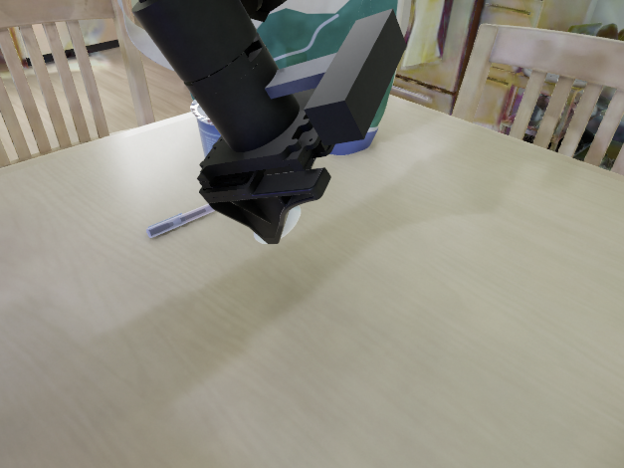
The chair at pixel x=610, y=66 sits 0.792 meters from the camera.
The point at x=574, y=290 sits 0.459 meters from the camera.
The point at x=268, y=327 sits 0.406 meters from the camera.
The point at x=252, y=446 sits 0.320 meters from the camera.
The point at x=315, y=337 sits 0.399 meters from the camera.
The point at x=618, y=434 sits 0.340 meters from the camera.
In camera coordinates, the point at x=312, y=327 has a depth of 0.408 meters.
